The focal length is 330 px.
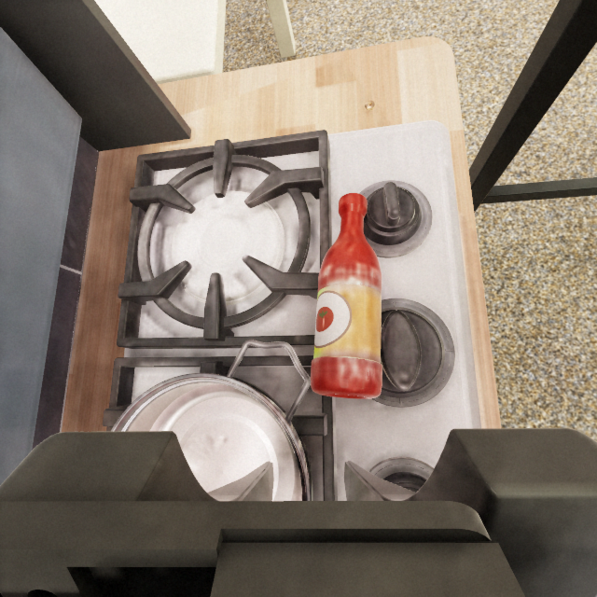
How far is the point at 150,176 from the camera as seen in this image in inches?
9.23

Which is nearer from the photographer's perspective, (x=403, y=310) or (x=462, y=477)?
(x=462, y=477)

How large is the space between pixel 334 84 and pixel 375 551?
0.275 meters

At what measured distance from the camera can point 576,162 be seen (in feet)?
2.320

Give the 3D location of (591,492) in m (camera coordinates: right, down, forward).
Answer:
(0.035, 0.023, 0.039)

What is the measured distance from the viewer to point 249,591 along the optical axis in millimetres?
31

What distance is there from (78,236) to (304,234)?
0.176 meters

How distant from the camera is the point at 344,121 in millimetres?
232

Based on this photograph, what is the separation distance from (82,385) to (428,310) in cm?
23.3

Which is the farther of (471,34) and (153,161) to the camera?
(471,34)

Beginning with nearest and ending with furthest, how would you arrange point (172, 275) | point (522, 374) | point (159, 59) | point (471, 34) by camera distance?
1. point (172, 275)
2. point (159, 59)
3. point (522, 374)
4. point (471, 34)

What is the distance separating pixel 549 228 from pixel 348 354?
2.506ft

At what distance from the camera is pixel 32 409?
17.4 cm

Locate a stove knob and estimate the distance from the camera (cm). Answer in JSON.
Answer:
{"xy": [396, 207], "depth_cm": 17.6}

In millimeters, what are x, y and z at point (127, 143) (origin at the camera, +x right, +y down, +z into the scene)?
(-134, -122, 259)

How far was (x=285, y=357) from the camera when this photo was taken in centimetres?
18.1

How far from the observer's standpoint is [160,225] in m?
0.229

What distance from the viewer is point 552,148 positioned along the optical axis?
28.44 inches
